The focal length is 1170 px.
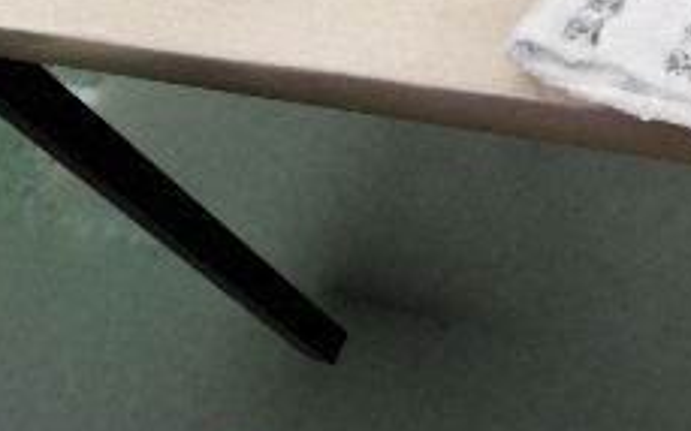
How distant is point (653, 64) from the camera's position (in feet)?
1.02

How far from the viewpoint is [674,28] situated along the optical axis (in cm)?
31.3

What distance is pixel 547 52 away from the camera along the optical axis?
0.33 metres

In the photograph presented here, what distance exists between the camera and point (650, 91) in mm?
307
